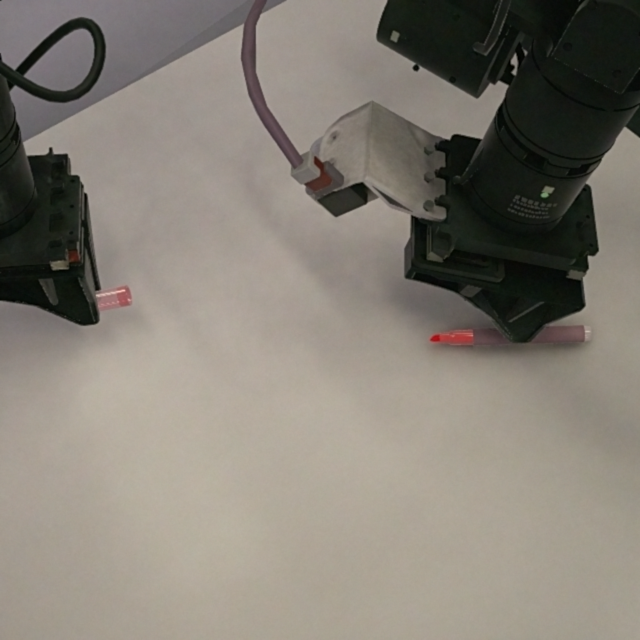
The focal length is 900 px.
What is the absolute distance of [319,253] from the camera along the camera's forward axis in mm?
656

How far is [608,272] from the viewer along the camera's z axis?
60.9 cm

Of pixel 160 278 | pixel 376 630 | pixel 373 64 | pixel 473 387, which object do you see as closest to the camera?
pixel 376 630

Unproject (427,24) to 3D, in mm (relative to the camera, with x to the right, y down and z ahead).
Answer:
(49, -134, 408)

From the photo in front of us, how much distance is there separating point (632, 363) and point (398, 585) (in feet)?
0.670

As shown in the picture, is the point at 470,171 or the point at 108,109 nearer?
the point at 470,171

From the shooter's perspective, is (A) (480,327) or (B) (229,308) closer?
(A) (480,327)

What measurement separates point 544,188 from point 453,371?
6.93 inches

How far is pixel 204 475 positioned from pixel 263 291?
14.4 centimetres

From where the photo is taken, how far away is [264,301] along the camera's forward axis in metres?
0.640

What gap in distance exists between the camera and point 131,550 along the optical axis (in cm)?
55.1

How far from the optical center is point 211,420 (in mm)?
593

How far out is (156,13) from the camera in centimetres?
82.5

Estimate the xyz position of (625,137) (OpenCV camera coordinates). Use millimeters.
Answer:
(228, -136, 672)

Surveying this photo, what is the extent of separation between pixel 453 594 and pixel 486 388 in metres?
0.134

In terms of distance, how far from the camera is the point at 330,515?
54.4 cm

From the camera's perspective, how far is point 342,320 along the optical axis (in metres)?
0.621
